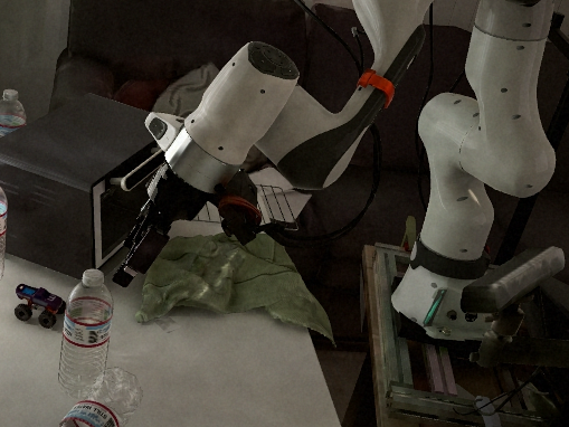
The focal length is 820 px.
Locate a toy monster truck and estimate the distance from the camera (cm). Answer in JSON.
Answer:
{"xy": [36, 295], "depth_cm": 126.6}

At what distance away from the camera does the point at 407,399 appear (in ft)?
4.24

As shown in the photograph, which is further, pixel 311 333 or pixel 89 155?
pixel 311 333

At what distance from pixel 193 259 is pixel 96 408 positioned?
47.3 centimetres

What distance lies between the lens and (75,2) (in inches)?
105.50

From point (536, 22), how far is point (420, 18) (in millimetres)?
247

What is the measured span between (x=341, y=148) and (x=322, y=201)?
164.5 centimetres

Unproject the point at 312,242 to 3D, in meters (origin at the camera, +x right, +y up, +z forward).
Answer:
(0.083, -0.085, 2.433)

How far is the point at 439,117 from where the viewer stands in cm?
135.9

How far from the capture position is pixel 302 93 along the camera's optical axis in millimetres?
1031

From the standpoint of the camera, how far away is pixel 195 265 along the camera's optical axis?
148.1 cm

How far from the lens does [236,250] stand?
153.3cm

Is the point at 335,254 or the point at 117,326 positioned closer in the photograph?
the point at 117,326

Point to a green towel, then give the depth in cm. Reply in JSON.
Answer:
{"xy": [225, 288], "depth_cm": 142.7}

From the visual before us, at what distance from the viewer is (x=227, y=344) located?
4.377ft

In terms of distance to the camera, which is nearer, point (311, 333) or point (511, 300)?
point (511, 300)

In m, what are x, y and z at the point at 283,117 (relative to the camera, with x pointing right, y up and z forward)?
(-0.001, 0.117, 1.008)

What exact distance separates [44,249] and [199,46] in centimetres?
153.5

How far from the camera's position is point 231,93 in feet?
3.07
